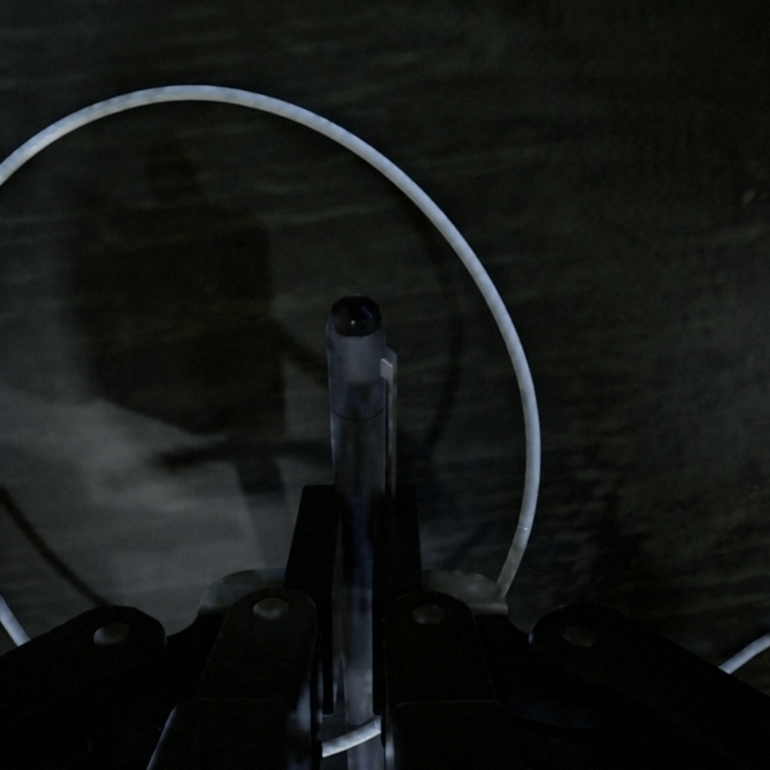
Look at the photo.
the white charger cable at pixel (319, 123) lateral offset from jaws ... 0.9 centimetres to the left
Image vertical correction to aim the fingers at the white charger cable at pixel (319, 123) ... Up
